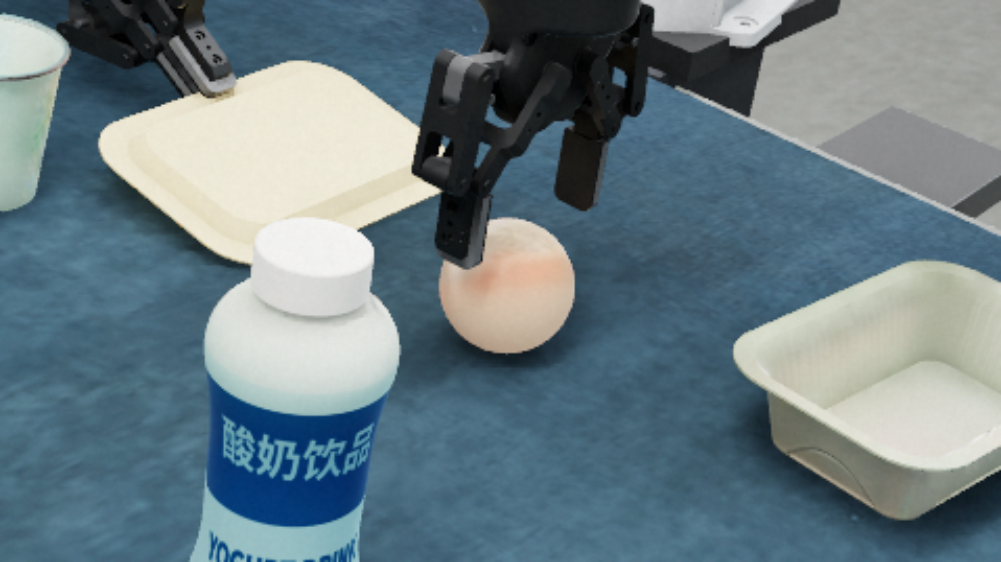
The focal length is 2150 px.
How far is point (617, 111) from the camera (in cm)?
102.1
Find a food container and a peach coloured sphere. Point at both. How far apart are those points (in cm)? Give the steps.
Food container: at (870, 356), depth ≈ 105.3 cm
Peach coloured sphere: at (519, 255), depth ≈ 99.4 cm
Gap in the image plane ≈ 17.5 cm
Depth gap = 105.3 - 99.4 = 5.9 cm
Straight-line distance = sqrt(gap in the image plane^2 + depth gap^2) = sqrt(17.5^2 + 5.9^2) = 18.5 cm
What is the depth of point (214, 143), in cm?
110.6
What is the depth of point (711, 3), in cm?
138.9
